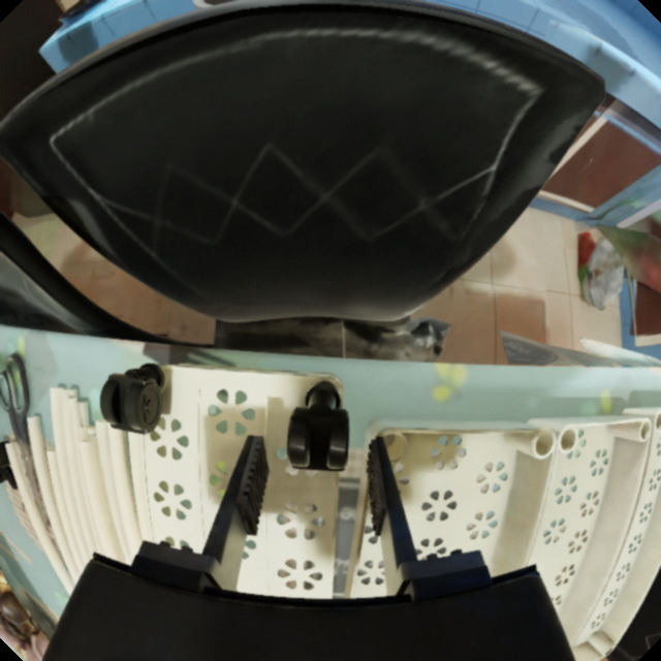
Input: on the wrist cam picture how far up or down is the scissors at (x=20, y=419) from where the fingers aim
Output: 0.07 m down
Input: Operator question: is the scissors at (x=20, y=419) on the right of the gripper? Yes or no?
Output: no
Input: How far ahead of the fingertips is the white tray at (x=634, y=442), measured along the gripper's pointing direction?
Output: around 0.02 m
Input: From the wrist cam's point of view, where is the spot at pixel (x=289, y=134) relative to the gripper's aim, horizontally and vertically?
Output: 0.02 m to the left and 0.15 m up
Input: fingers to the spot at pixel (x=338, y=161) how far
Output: around 0.18 m
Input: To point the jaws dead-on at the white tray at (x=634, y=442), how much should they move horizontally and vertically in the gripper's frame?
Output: 0.29 m to the right and 0.06 m down
